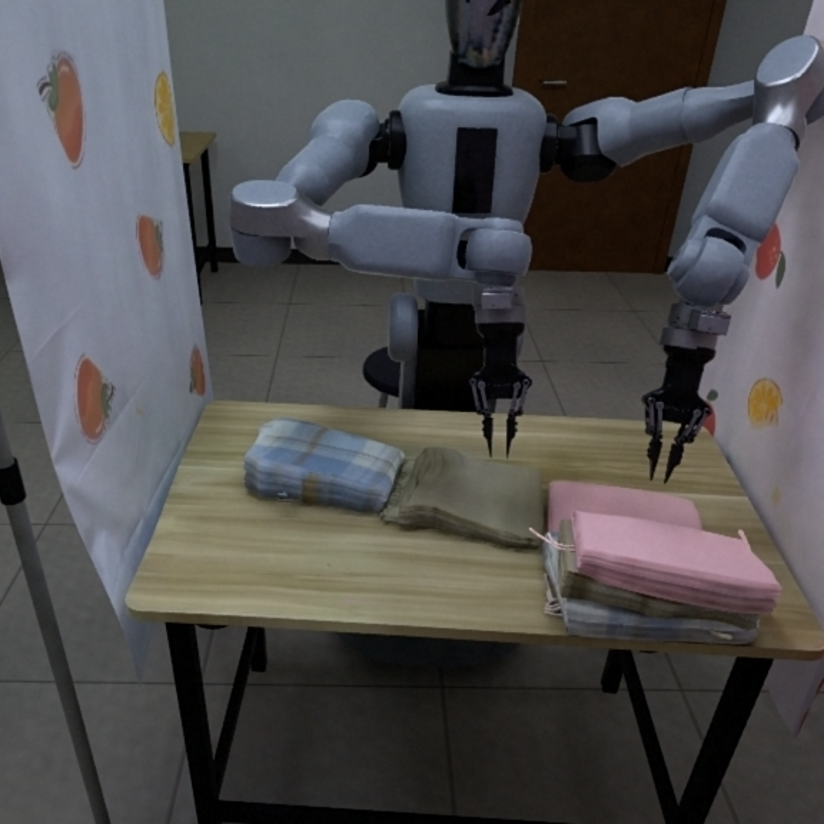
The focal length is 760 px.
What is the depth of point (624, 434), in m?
1.524
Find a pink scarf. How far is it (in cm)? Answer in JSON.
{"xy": [668, 552], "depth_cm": 102.0}
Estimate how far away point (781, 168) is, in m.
1.071
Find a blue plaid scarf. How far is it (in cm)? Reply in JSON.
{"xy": [286, 462], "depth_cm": 129.5}
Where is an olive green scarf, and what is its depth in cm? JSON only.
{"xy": [461, 481], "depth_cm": 130.8}
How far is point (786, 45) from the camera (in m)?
1.126
